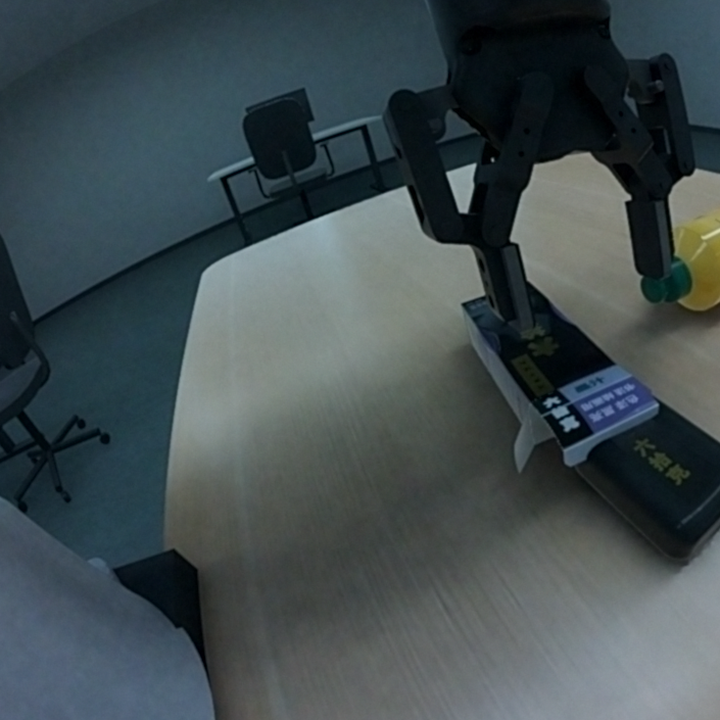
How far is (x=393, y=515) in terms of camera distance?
0.663ft

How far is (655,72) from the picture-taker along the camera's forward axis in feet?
0.410

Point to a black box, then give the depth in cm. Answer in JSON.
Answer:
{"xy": [598, 404], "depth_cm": 16.3}

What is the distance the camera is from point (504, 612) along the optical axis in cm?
14.4

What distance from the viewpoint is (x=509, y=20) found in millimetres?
107

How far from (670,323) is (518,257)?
0.164m

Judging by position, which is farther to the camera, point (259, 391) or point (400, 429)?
point (259, 391)

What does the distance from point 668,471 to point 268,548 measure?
7.51 inches

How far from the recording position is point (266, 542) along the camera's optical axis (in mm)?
212

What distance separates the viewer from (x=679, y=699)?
85mm

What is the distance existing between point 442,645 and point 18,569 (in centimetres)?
15.3

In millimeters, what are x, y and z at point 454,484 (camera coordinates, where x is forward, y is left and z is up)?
(204, -46, -62)

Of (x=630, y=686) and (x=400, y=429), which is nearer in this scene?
(x=630, y=686)

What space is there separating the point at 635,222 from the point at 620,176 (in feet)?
0.076

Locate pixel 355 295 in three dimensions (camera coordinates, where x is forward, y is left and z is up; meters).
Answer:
(0.413, 0.004, 0.062)

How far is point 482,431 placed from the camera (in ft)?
0.739

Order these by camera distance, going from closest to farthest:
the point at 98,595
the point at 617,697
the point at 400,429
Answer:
the point at 617,697 → the point at 98,595 → the point at 400,429

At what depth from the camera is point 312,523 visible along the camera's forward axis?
21.4 cm
